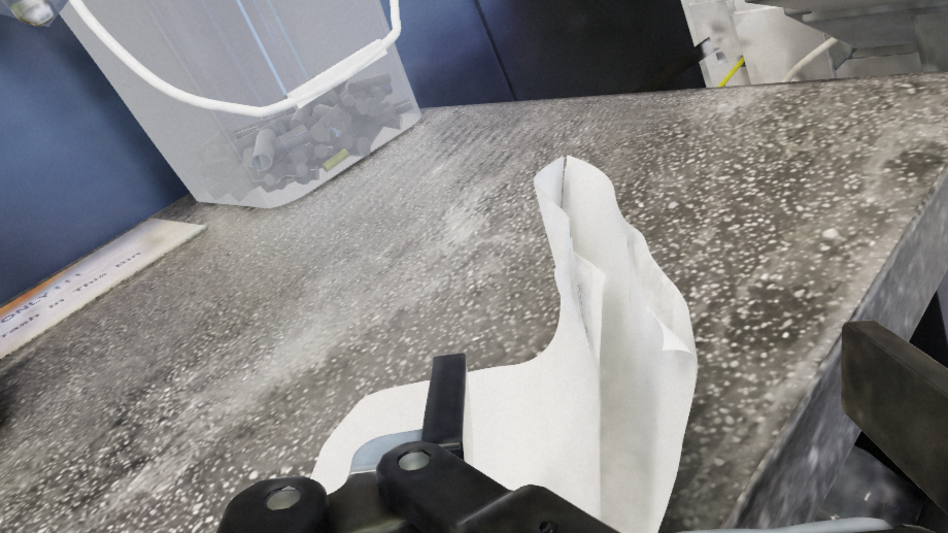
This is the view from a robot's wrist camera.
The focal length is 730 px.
Gripper-to-clear plastic bucket near (x=276, y=36) alignment offset, please. (in mm) Say it as you would aloud. one hundred seventy-four millimetres to the left, seventy-two millimetres up
What is the lateral distance, with direction, from the gripper tips to the spot at pixel (x=12, y=442)? (in mm) Say it as you would aloud. two hundred sixty-seven millimetres to the left
How much space is there between your fingertips and the spot at pixel (x=933, y=328)? (in mm) Say it as you would aloud. two hundred seventy-three millimetres
